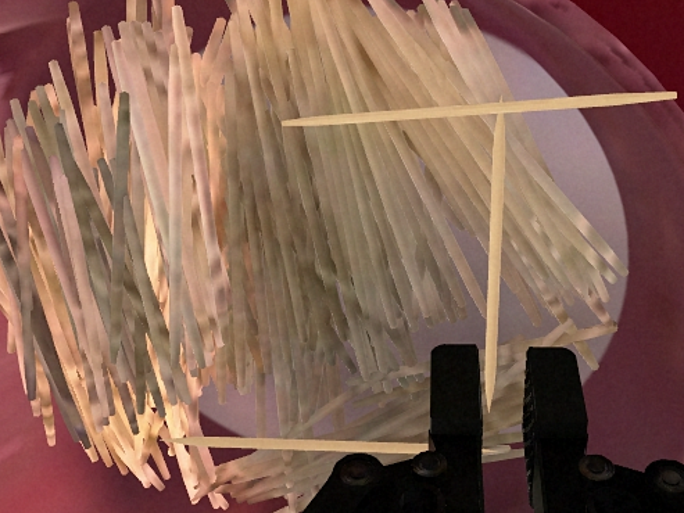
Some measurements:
Where along the depth axis is the tan wooden skewer located at (490, 355), counting from the camera? I need it in inches.
Answer: 7.1 inches.
How long would a straight line from the tan wooden skewer located at (490, 355) to the spot at pixel (278, 379) be? I need it in inches.
Answer: 1.6 inches.
What's the depth of the skewer handful located at (354, 268) in this frame? I need it in inches.
Answer: 6.9 inches.
Find out if the spot at pixel (278, 379) is farther than 20 inches from the camera
Answer: No.
Which has the larger depth value, the spot at pixel (505, 106) or the spot at pixel (33, 314)?
Answer: The spot at pixel (33, 314).
Can you tell how far the spot at pixel (605, 340) is from the camera? I need it in inches.
Answer: 7.2 inches.
Give me the range from the camera to the spot at pixel (398, 204). I need it in inches.
Answer: 6.7 inches.
